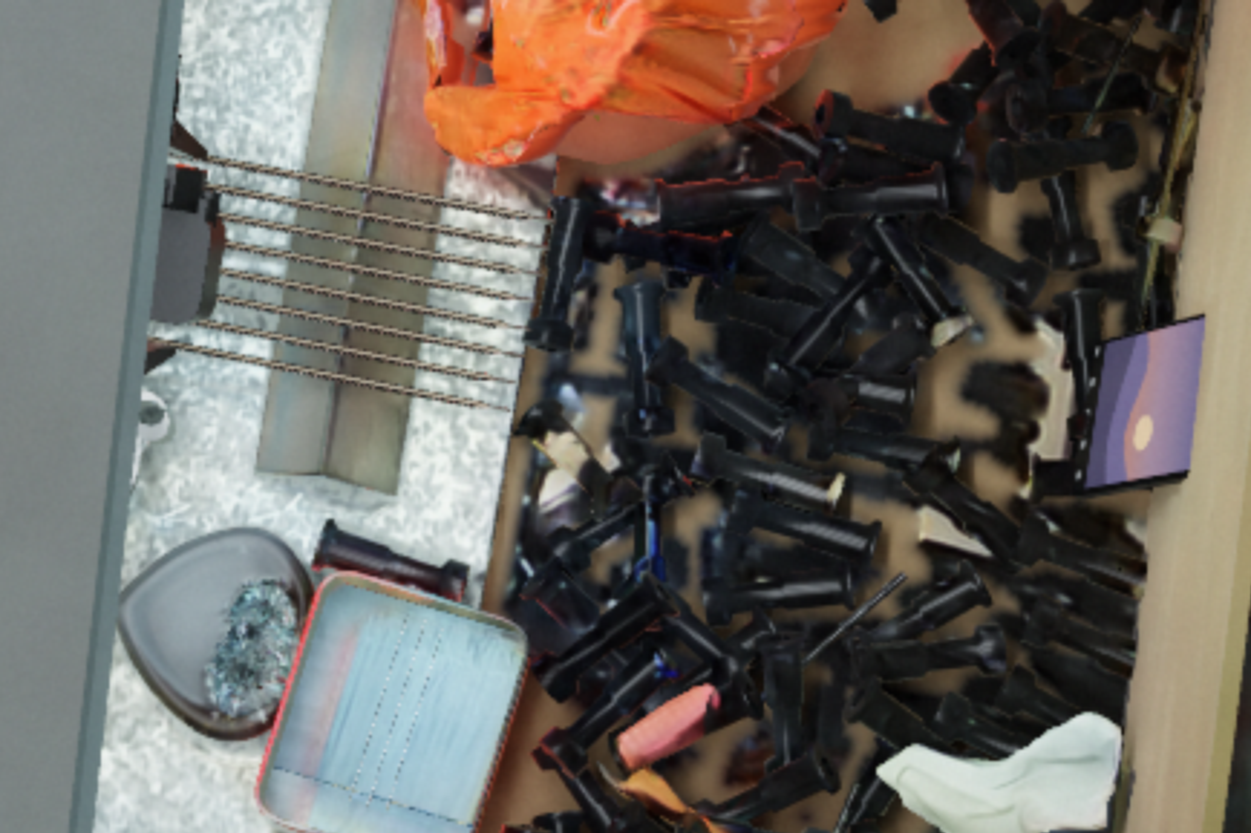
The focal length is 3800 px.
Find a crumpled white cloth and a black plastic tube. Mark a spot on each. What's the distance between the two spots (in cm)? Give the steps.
Crumpled white cloth: at (1013, 831), depth ~ 174.8 cm
Black plastic tube: at (880, 275), depth ~ 180.0 cm
Offset across the image ~ 26.6 cm
Depth offset = 180.0 - 174.8 = 5.2 cm
Distance = sqrt(offset across the image**2 + depth offset**2) = sqrt(26.6**2 + 5.2**2) = 27.1 cm
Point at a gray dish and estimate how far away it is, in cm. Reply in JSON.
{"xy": [180, 638], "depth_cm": 179.3}
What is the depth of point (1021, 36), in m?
1.806
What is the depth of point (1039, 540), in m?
1.812
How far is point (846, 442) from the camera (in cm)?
181.7
